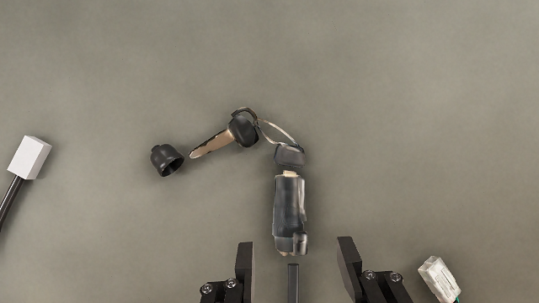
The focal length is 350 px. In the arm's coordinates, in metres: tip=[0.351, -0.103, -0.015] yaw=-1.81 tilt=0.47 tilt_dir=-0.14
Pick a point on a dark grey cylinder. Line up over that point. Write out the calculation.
Dark grey cylinder: at (292, 231)
Spot straight below the gripper: (294, 241)
Gap right in the picture ≈ 0.000 m
Gap up in the picture ≈ 0.006 m
Picture right, in the arm's axes = (cos(yaw), sin(yaw)) = (cos(-1.81), sin(-1.81)) = (-0.237, -0.972)
Picture up, in the arm's axes = (-sin(yaw), cos(yaw)) = (0.972, -0.237)
Move = gap right × picture right + gap up × picture up = 0.000 × (-0.237, -0.972) + 0.006 × (0.972, -0.237) = (0.006, -0.001) m
Goal = tip + move = (0.351, -0.103) + (0.006, -0.001) = (0.357, -0.104) m
Distance to move = √(0.006² + (-0.001)²) = 0.006 m
Lined up to begin with (within 0.02 m)? 0.006 < 0.02, so yes
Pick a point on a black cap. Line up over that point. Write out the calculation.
Black cap: at (167, 162)
Spot straight below the gripper: (294, 241)
Gap right in the picture ≈ -0.077 m
Gap up in the picture ≈ 0.051 m
Picture right, in the arm's axes = (cos(yaw), sin(yaw)) = (cos(-1.81), sin(-1.81)) = (-0.237, -0.972)
Picture up, in the arm's axes = (-sin(yaw), cos(yaw)) = (0.972, -0.237)
Move = gap right × picture right + gap up × picture up = -0.077 × (-0.237, -0.972) + 0.051 × (0.972, -0.237) = (0.068, 0.063) m
Goal = tip + move = (0.351, -0.103) + (0.068, 0.063) = (0.419, -0.040) m
Distance to move = √(0.068² + 0.063²) = 0.093 m
Lined up to begin with (within 0.02 m)? 0.093 ≥ 0.02, so no
